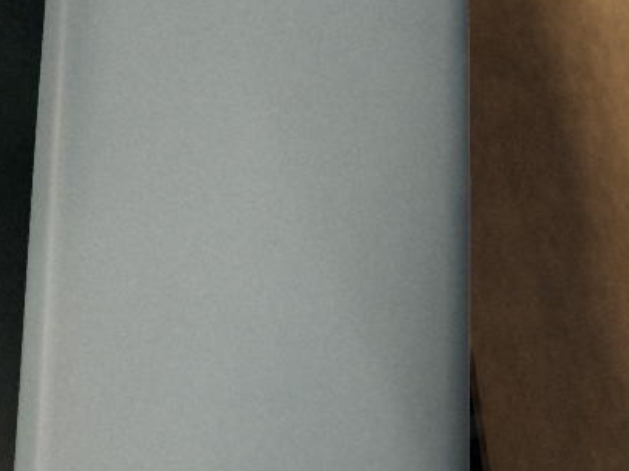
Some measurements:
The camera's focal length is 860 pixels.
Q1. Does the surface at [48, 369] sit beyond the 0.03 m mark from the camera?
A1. yes

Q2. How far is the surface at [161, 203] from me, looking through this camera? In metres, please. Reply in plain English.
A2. Roughly 0.065 m from the viewpoint.

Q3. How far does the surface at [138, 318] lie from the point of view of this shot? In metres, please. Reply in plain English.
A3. The surface at [138, 318] sits about 0.064 m away.

